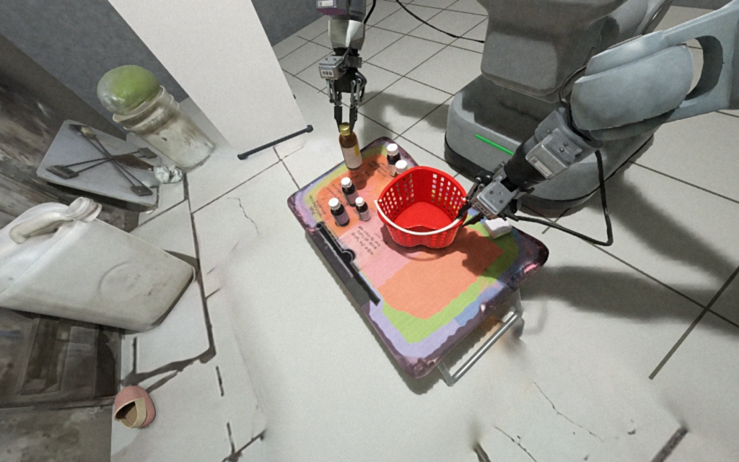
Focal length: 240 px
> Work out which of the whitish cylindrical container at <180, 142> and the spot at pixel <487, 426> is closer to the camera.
The spot at pixel <487, 426>
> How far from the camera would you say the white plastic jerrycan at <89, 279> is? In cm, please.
~80.2cm
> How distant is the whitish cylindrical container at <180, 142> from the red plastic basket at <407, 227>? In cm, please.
~160.5cm
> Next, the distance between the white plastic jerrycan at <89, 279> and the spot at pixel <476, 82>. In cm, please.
~152.7cm
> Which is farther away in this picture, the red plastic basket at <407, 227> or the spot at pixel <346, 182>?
The spot at pixel <346, 182>
